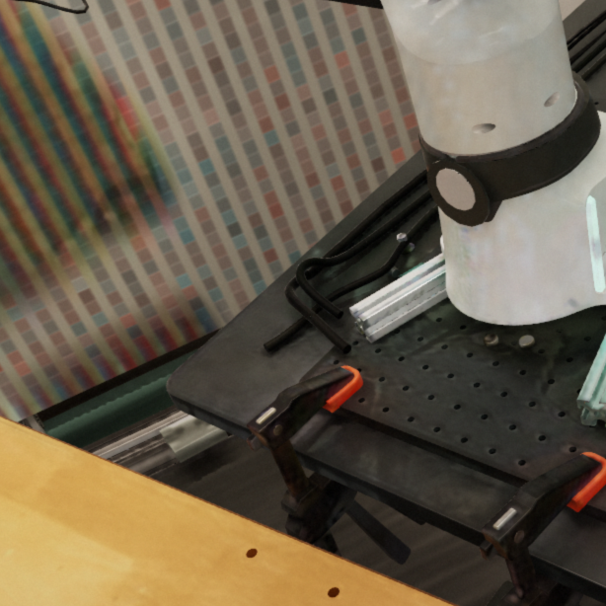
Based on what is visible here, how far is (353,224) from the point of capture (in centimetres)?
108.0

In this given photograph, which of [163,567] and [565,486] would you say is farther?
[163,567]

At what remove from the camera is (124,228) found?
2.009m

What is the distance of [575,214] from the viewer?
2.472 feet

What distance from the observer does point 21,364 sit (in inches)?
81.57

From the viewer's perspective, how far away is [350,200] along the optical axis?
2104 mm

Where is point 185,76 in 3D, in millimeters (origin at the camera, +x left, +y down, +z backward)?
(202, -388, -1917)

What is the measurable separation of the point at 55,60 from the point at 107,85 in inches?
3.60

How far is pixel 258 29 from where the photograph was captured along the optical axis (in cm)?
191.4

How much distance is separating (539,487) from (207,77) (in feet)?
4.526

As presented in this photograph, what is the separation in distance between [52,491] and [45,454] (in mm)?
51

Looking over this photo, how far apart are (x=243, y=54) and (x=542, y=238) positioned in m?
1.253

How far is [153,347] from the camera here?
2130 mm

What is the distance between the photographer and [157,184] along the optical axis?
1.988 meters

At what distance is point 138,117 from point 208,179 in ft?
0.554

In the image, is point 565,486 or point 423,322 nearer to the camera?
point 565,486

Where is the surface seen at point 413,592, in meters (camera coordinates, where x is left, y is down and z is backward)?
(-0.072, 0.189, -0.706)

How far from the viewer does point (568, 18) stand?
128.2cm

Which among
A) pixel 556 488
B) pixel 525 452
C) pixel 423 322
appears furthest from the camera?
pixel 423 322

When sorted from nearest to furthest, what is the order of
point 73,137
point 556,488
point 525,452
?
point 556,488
point 525,452
point 73,137

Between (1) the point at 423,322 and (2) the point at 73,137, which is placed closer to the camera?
(1) the point at 423,322

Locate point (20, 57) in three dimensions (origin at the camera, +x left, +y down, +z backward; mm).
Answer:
(459, -398, -1833)

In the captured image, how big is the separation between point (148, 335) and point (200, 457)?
26.0cm
